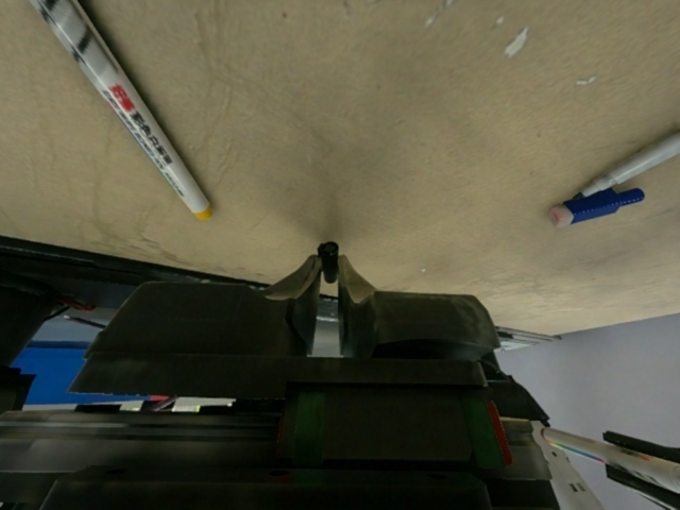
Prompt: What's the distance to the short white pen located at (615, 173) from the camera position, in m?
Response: 0.113 metres.

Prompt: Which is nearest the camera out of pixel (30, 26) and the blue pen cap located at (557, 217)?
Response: Pixel (30, 26).

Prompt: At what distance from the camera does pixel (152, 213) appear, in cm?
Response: 13.6 centimetres.

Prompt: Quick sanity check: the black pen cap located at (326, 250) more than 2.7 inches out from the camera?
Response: Yes.

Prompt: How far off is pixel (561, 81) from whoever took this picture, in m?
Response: 0.083 metres.

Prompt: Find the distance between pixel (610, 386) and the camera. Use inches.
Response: 17.4 inches.

